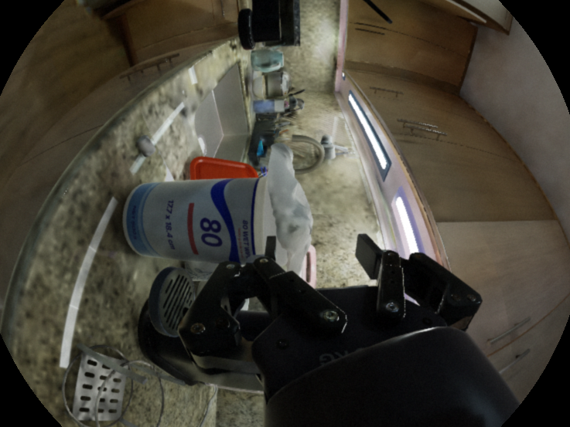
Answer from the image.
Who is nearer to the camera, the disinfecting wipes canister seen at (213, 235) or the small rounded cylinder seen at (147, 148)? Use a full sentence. Of the disinfecting wipes canister seen at (213, 235) and the small rounded cylinder seen at (147, 148), the one in front from the camera's view is the disinfecting wipes canister.
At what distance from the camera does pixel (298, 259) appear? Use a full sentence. The distance between the lens and pixel (298, 259) is 193mm.
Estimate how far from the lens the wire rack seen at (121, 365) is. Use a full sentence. The range from the camera to the wire rack seen at (121, 365) is 114mm.
